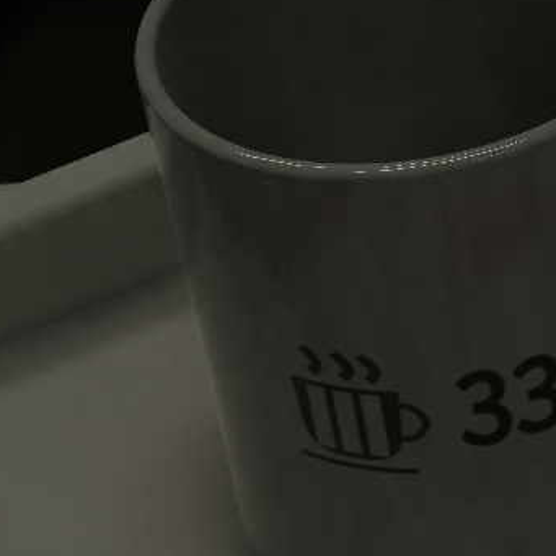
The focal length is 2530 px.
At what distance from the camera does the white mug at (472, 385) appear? The depth is 36.1 cm.
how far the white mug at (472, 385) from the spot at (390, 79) Approximately 7.8 cm.
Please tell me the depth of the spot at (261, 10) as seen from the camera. The depth is 40.3 cm.
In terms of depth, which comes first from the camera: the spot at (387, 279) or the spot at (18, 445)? Should be the spot at (387, 279).
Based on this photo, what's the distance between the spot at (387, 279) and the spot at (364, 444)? The distance is about 3.3 cm.
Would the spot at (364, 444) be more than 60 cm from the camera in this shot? No.
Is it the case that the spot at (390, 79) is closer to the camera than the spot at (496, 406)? No.
